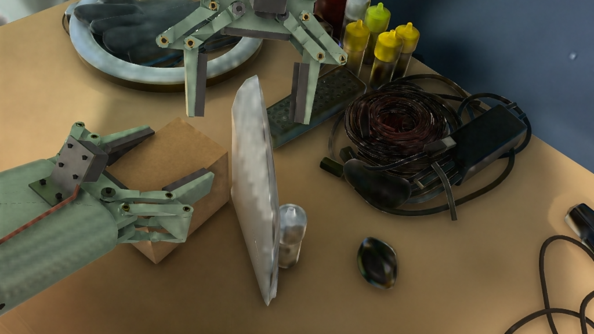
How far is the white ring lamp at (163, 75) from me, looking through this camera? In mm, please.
617 mm

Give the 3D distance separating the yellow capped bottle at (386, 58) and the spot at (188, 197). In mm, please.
315 mm

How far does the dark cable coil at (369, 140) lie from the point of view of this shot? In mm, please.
559 mm

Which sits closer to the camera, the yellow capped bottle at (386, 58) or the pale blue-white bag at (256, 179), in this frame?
the pale blue-white bag

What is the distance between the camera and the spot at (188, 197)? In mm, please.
436 mm

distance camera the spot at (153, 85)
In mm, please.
620 mm

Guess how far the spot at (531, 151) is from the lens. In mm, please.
627 mm

